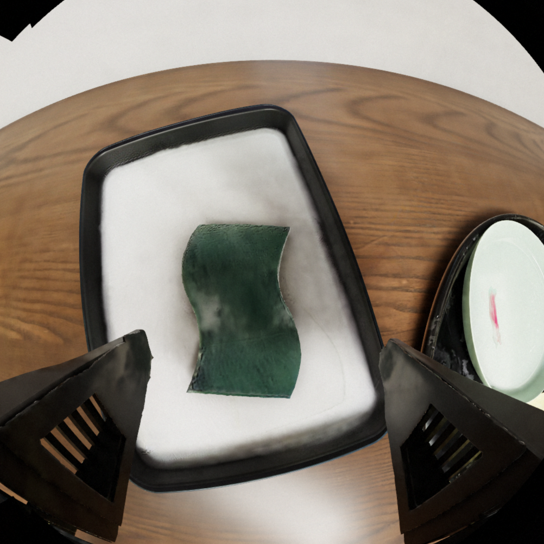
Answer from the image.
### What's the distance to the point at (411, 214) from the camera position? Round it.
~23 centimeters.

### Which is the more faraway one, the green sponge near (221, 298) or the point at (498, 397)?
The green sponge near (221, 298).

### i need the depth for the point at (286, 354)
Round it.
~16 centimeters.

### Let me know the depth of the point at (233, 491). Round it.
~16 centimeters.

### At what distance from the camera does the point at (327, 329) appear? Round it.
~18 centimeters.

### Depth reading at the point at (418, 400)? Round it.
~7 centimeters.

### Would the point at (434, 431) be more than 4 centimeters from the camera in this shot? Yes or no?
Yes.

